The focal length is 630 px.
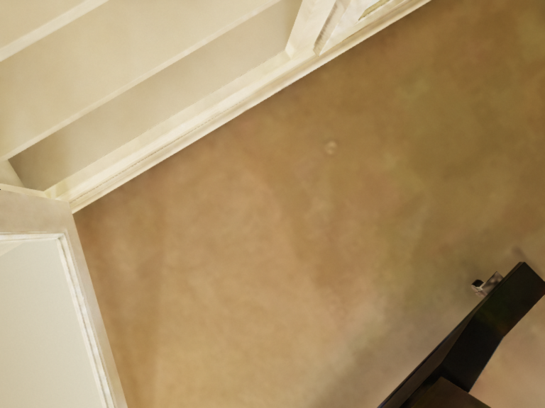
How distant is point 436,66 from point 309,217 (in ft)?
1.29

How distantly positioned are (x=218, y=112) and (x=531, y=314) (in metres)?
0.73

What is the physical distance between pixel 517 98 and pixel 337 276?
1.674ft

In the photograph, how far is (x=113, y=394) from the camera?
1010 mm

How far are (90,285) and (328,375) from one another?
0.48 m

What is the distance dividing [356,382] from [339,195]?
364 millimetres

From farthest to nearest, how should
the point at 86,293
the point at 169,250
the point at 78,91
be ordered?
the point at 169,250 → the point at 86,293 → the point at 78,91

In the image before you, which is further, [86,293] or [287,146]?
[287,146]

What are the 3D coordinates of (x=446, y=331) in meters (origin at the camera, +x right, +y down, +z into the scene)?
(0.342, 0.251, 1.240)

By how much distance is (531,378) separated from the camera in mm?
1252

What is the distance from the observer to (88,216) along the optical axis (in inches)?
46.79

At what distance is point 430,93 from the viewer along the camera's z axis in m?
1.25

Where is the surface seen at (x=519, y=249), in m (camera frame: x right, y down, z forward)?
(0.494, 0.091, 1.257)

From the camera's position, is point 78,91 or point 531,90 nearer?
point 78,91

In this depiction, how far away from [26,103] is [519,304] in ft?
2.88

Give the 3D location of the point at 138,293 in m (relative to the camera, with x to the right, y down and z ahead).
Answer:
(-0.253, 0.170, 1.192)

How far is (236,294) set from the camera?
3.962 feet

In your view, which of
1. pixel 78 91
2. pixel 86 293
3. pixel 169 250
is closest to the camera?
pixel 78 91

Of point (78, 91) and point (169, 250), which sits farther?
point (169, 250)

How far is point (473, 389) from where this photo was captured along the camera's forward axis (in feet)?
4.07

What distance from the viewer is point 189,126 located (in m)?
1.15

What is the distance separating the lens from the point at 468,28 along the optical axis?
126.0cm

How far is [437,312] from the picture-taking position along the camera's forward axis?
1.24m
